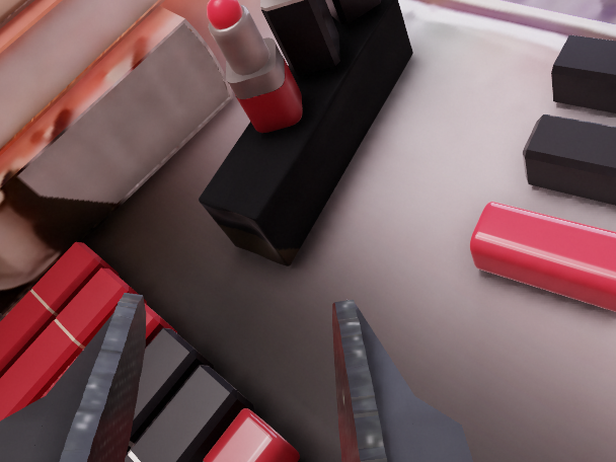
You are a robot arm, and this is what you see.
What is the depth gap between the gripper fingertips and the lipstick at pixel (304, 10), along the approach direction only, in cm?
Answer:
14.9 cm
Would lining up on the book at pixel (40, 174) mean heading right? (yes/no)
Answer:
no
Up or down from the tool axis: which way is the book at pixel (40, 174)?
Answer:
down
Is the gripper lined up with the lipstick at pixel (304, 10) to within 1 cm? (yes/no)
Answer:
no
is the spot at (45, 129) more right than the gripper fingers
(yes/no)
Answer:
no
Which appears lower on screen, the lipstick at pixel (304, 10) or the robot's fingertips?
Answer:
the robot's fingertips
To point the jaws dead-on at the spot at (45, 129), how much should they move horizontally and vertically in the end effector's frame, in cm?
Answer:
left by 9.4 cm and down by 4.4 cm
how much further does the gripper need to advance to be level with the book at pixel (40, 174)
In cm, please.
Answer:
15.7 cm
